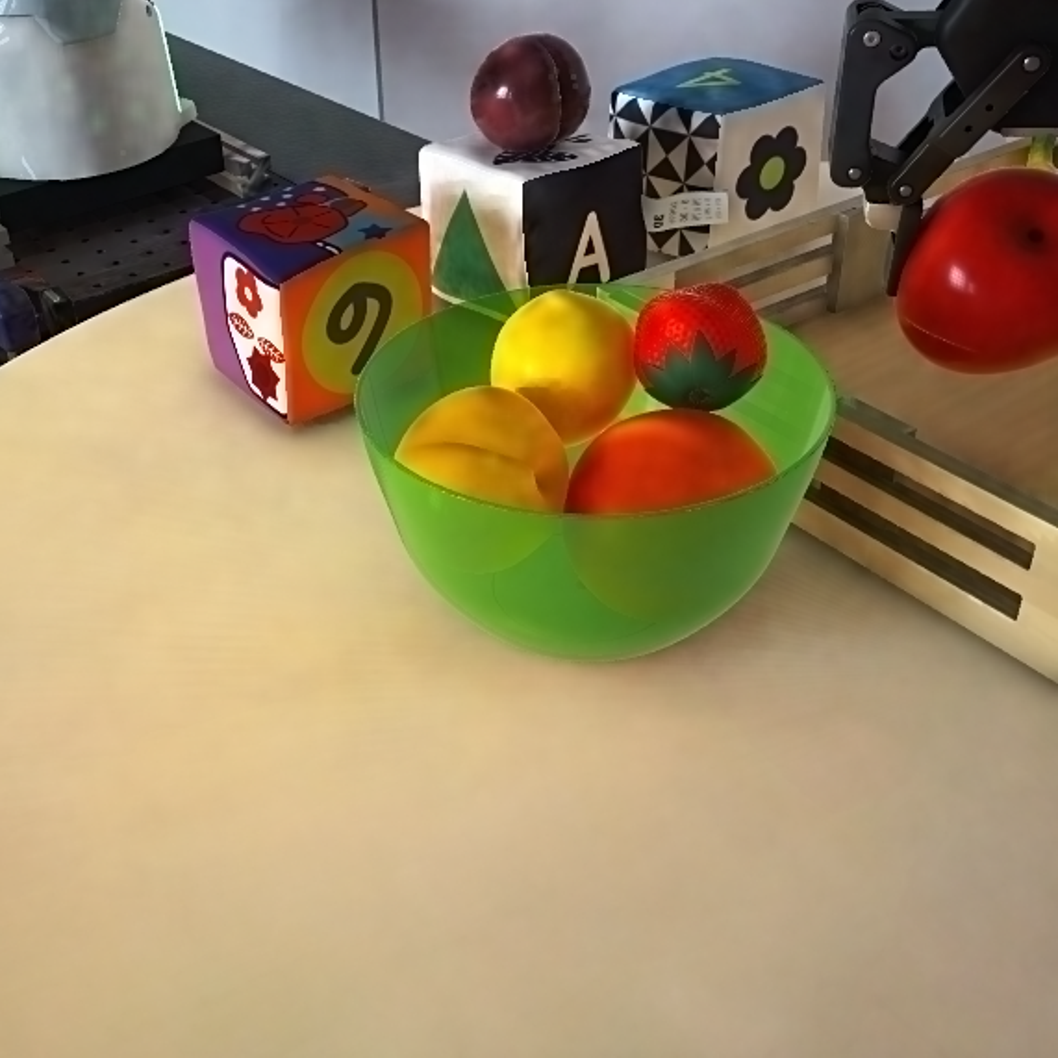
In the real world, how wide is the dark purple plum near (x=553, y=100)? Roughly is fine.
roughly 0.06 m
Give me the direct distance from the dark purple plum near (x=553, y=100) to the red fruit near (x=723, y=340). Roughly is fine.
roughly 0.21 m
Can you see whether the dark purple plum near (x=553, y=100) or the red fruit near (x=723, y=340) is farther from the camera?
the dark purple plum
